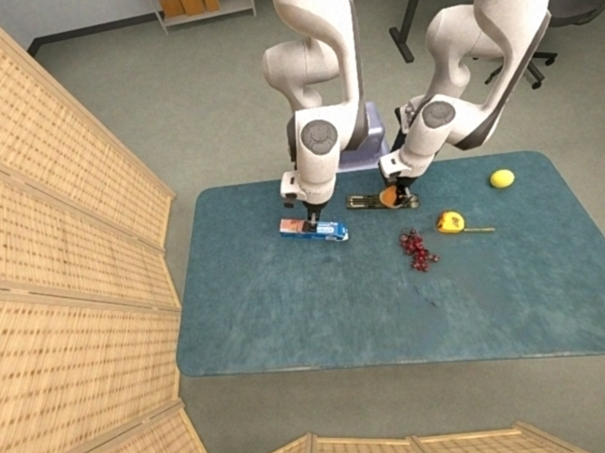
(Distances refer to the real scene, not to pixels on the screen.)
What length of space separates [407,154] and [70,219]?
4.622 ft

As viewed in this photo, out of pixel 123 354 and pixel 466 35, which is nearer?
pixel 466 35

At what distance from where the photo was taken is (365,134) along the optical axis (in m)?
0.494

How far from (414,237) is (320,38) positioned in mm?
605

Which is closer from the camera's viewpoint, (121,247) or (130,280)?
(130,280)

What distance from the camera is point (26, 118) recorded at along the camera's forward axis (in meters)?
0.881

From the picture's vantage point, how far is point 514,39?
1.481 ft

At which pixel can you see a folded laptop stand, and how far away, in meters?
[361,204], 0.846 meters

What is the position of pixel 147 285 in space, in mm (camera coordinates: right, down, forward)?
(-906, 345, 1219)

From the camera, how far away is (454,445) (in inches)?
39.15

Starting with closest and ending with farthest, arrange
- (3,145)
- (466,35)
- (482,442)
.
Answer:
(466,35) < (3,145) < (482,442)

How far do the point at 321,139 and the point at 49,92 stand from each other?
1.408 metres

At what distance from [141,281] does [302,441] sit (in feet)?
3.947

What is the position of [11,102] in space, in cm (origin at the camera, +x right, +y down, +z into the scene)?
(-115.5, -49.0, 83.9)

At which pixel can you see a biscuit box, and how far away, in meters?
[334,228], 0.775 meters

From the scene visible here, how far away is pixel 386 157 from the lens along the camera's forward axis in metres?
0.668

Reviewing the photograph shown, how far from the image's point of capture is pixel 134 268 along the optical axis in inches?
47.05

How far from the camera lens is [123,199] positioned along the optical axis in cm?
131.8

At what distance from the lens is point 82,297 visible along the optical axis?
79.1 cm

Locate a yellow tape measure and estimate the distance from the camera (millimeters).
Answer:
(450, 219), 789 millimeters
